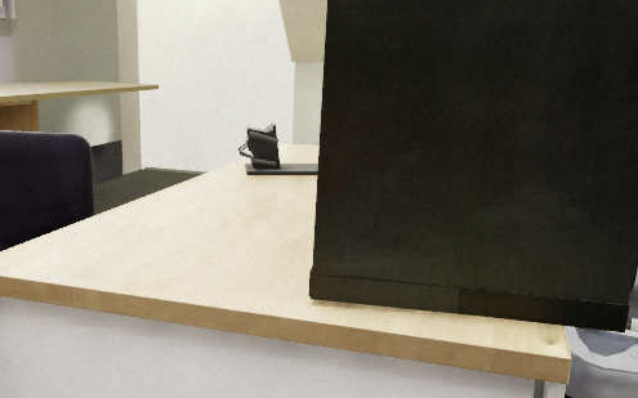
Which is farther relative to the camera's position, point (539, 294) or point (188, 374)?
point (188, 374)

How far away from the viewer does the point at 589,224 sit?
79.5 cm

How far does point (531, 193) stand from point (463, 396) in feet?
0.849

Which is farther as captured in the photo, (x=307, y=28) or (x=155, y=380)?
(x=307, y=28)

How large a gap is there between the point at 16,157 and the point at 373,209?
97.9 centimetres

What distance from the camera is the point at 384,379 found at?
82.8cm

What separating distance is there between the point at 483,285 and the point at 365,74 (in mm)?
300

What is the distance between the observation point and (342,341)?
80.1cm

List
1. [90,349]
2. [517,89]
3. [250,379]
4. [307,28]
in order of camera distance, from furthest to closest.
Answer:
[307,28] → [90,349] → [250,379] → [517,89]

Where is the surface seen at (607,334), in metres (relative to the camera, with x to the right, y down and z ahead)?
(0.968, 0.456, 2.242)

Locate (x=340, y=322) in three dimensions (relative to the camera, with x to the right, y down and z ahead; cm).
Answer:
(2.7, 15.2, 80.4)

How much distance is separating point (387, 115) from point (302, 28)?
5.106ft

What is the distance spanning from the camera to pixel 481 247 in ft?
2.678

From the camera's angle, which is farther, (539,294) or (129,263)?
(129,263)

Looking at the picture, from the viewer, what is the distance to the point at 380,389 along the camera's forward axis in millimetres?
832

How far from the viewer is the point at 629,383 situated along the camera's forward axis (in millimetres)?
2196

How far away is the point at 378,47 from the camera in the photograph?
0.779m

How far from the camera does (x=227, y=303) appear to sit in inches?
33.51

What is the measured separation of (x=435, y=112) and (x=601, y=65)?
0.616 feet

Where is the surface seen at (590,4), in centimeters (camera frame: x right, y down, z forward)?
(29.9, -21.4, 74.2)

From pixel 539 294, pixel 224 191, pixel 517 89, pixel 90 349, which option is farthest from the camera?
pixel 224 191

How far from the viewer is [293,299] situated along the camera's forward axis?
0.874 metres

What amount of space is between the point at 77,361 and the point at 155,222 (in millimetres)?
356
